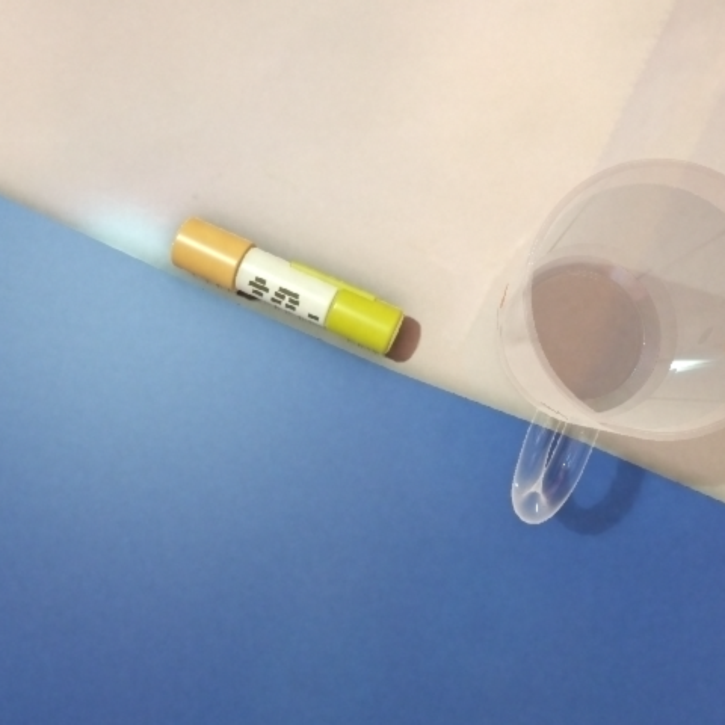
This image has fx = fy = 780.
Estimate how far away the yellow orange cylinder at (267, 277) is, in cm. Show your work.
Physical size: about 6.6 cm
Edges: (175, 237), (330, 305)
Size in the image = sqrt((330 - 175)^2 + (305 - 237)^2) = 169 px
Depth = focal length * physical size / size in the image = 780 * 6.6 / 169 = 30.5 cm
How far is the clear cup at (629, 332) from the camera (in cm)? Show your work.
Physical size: about 7.4 cm
Edges: (560, 199), (684, 439)
Size in the image = sqrt((684 - 560)^2 + (439 - 199)^2) = 270 px
Depth = focal length * physical size / size in the image = 780 * 7.4 / 270 = 21.4 cm
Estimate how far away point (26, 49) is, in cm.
32.4
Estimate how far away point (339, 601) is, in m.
0.31
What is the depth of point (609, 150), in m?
0.34
